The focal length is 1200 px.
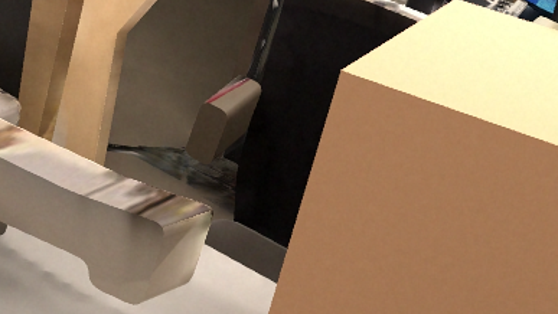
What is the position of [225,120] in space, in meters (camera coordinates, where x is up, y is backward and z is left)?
(0.068, -2.215, 0.098)

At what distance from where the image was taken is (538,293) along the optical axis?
4.386 ft

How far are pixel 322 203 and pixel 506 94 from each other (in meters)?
0.250

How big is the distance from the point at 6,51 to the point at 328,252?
1251 mm

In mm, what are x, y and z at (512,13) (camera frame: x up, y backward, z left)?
(350, -2928, -570)

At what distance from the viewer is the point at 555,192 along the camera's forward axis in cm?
128.7

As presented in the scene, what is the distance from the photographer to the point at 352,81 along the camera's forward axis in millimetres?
1350

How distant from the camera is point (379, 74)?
136.2 cm

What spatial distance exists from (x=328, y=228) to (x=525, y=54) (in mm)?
340

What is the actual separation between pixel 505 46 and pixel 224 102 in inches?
31.63

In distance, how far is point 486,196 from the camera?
1325 millimetres

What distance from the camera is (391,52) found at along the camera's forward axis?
1.431 m

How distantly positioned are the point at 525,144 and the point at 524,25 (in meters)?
0.373

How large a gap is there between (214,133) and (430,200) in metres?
0.930

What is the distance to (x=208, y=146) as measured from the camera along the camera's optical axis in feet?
7.387

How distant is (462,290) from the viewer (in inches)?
54.28

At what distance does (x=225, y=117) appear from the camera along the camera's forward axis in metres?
2.213

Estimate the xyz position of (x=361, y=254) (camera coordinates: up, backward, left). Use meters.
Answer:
(-0.115, -1.423, -0.097)

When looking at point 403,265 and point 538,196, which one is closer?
point 538,196
